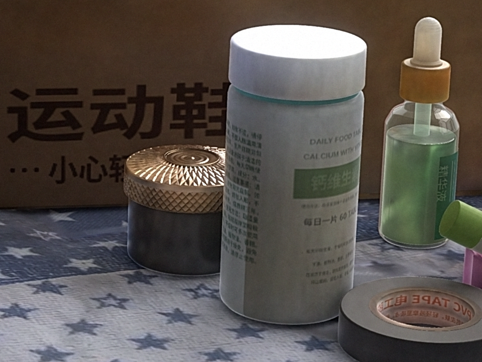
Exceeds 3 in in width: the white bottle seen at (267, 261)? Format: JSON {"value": false}
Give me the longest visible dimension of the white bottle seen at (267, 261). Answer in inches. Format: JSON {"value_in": 3.2}
